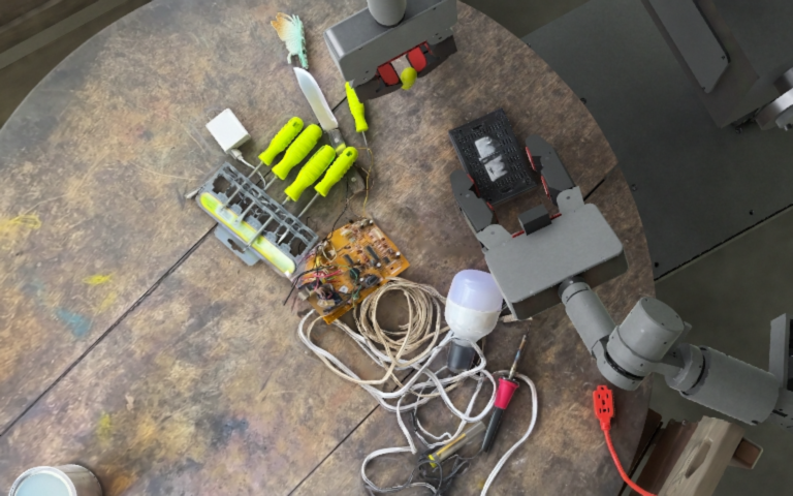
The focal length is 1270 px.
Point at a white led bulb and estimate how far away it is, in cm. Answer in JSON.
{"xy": [473, 307], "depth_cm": 188.5}
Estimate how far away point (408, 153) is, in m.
2.013
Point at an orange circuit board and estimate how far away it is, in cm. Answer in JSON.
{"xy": [354, 260], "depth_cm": 198.0}
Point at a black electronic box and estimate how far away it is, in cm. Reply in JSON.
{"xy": [484, 135], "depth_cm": 198.4}
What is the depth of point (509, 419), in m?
1.951
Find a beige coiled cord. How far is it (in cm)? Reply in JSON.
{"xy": [420, 295], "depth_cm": 195.7}
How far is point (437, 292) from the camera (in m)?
1.972
